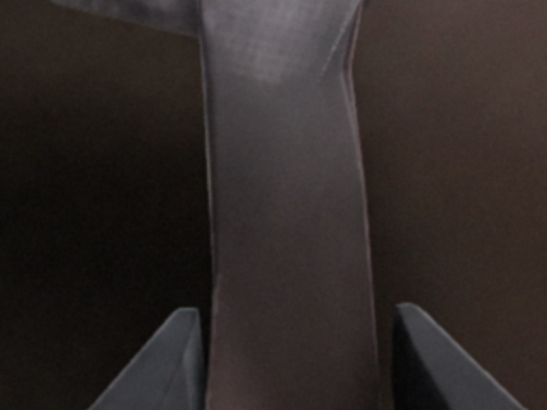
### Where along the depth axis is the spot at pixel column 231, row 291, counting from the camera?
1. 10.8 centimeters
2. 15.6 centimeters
1. 10.8 centimeters

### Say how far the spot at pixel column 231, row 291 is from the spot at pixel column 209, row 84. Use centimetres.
2.9 centimeters

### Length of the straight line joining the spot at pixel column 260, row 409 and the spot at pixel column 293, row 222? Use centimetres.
2.4 centimeters

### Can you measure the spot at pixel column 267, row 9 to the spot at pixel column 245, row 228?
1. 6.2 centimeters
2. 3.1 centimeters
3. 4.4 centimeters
2. 3.1 centimeters

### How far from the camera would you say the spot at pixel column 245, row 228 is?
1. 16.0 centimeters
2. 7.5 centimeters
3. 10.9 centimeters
3. 10.9 centimeters

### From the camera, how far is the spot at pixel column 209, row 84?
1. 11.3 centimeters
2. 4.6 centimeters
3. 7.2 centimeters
1. 11.3 centimeters

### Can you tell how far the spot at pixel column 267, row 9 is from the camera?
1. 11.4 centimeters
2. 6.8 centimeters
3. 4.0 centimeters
1. 11.4 centimeters

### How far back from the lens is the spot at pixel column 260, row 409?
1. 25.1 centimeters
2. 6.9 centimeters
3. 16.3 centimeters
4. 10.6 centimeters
4. 10.6 centimeters

